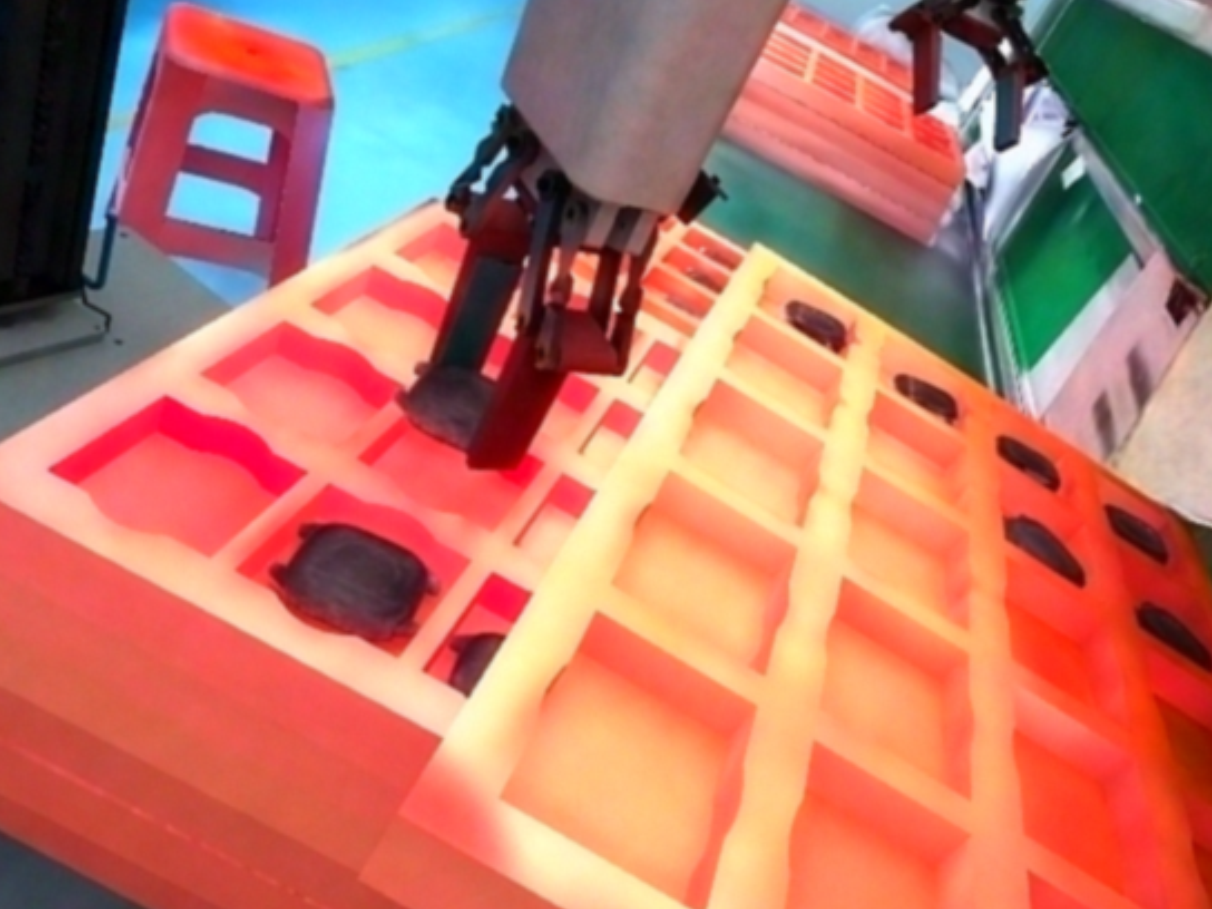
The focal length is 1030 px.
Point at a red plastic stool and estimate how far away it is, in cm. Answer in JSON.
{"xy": [154, 150], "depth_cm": 181.6}
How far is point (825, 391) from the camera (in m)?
0.57
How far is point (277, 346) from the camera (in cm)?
44.9
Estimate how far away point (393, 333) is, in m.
0.50
